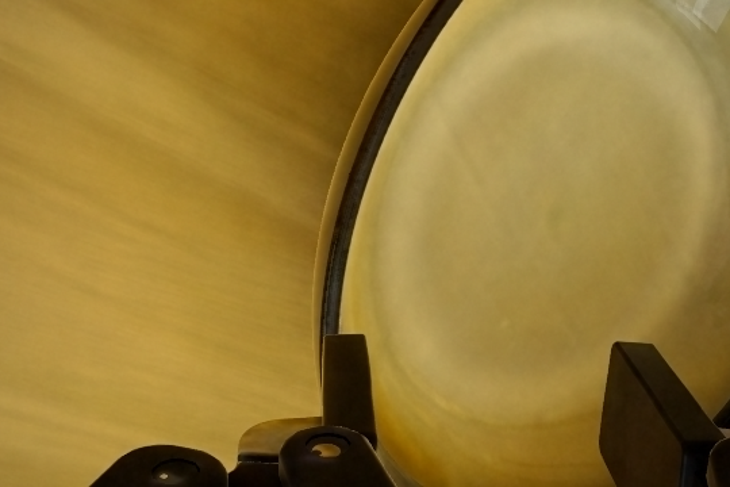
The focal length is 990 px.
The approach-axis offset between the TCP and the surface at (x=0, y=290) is 2 inches.
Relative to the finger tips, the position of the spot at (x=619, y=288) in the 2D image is higher.
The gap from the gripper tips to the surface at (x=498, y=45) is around 4 inches.
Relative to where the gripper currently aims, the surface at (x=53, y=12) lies 3 inches to the left and 2 inches up.
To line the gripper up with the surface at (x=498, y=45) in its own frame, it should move 1 inch to the right and 2 inches up.
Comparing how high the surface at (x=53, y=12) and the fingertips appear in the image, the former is higher.
